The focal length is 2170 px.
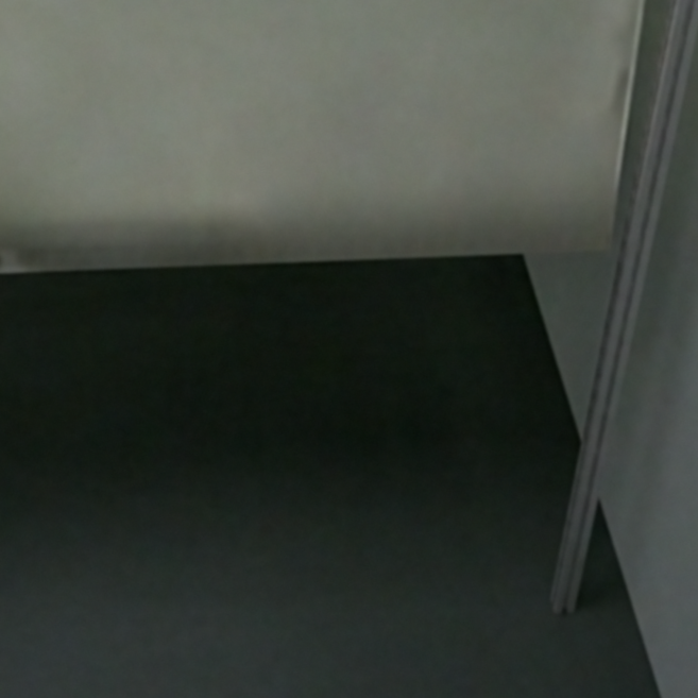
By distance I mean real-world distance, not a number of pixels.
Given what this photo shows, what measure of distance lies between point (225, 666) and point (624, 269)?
2.757 feet

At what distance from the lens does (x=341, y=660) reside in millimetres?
3122

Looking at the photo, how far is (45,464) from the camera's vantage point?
3.36 m

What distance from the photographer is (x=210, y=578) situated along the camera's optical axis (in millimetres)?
3216

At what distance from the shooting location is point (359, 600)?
320.3cm

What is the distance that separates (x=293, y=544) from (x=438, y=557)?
217mm

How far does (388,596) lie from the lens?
10.539ft

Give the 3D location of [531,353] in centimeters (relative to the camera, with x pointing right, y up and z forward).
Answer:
(30.4, -0.7, 360.8)

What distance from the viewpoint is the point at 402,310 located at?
3.66 metres

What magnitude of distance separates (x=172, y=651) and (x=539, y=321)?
92.5 centimetres

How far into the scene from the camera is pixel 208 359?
3546 millimetres

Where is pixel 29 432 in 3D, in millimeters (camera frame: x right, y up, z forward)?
(-495, -130, 3403)

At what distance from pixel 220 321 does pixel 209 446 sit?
0.938 feet

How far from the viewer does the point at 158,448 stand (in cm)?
339.6

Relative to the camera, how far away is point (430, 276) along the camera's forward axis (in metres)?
3.73

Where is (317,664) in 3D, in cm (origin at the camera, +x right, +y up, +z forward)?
(-4.5, -44.8, 311.4)

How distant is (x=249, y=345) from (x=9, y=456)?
17.61 inches

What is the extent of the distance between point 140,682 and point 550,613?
60.8 centimetres
